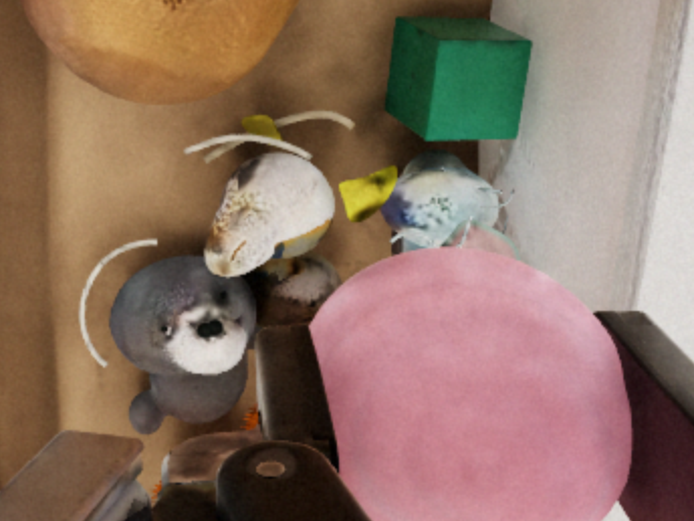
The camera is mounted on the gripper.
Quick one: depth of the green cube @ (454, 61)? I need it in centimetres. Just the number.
32.3
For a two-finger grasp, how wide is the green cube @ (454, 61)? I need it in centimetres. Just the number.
4.0
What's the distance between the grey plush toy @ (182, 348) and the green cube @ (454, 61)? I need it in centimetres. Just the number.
10.8
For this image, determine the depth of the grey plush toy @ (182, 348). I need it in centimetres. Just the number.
31.2
